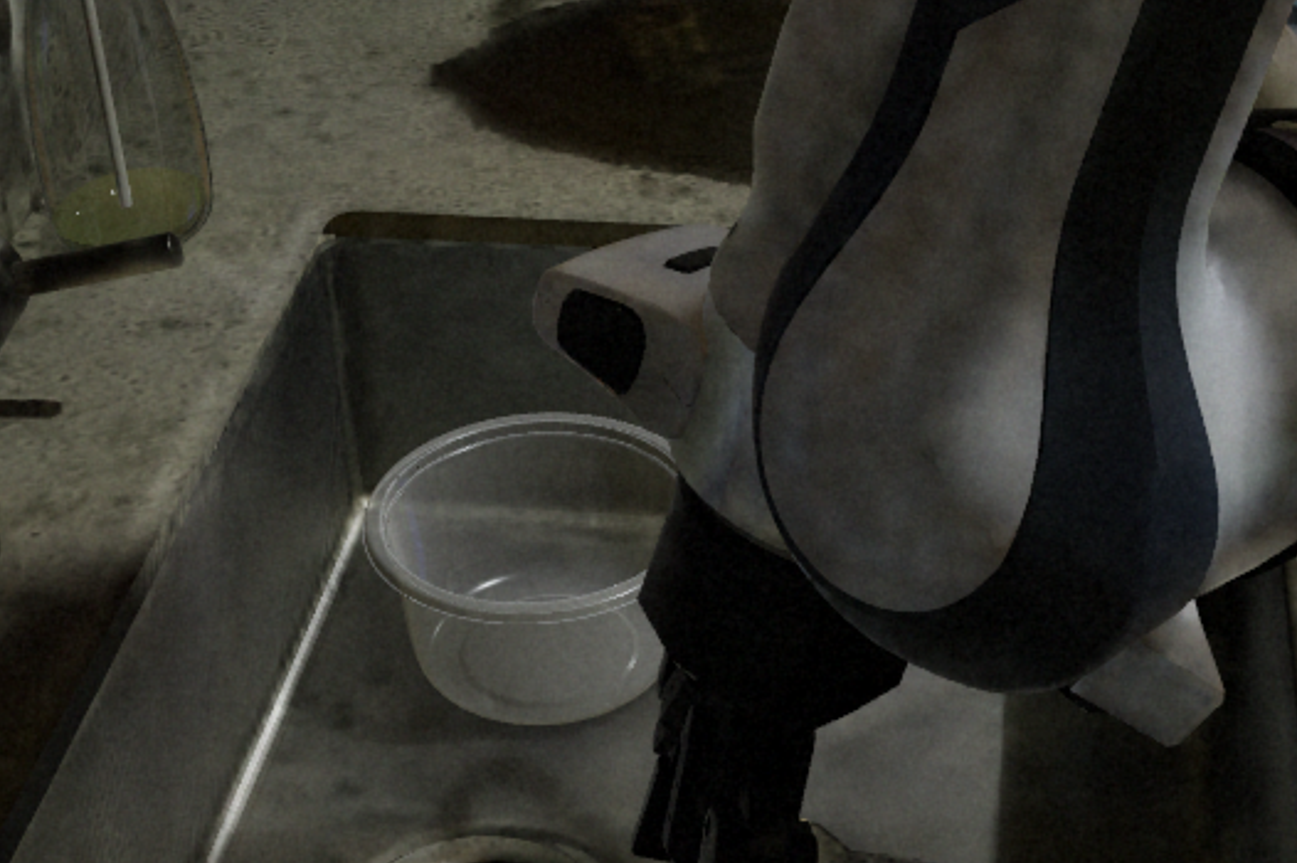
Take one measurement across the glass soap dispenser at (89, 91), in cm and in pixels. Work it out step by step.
Actual size ≈ 6.6 cm
Edge pixels: (27, 102), (192, 74)
Size in the image = sqrt((192 - 27)^2 + (102 - 74)^2) = 167 px
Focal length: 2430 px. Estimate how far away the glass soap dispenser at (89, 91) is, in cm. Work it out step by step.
Depth = focal length * actual size / size in the image = 2430 * 6.6 / 167 = 96.0 cm
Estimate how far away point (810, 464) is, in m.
0.46
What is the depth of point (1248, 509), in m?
0.46
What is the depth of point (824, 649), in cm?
62.3
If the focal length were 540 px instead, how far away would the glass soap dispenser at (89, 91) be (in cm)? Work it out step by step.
Depth = focal length * actual size / size in the image = 540 * 6.6 / 167 = 21.3 cm
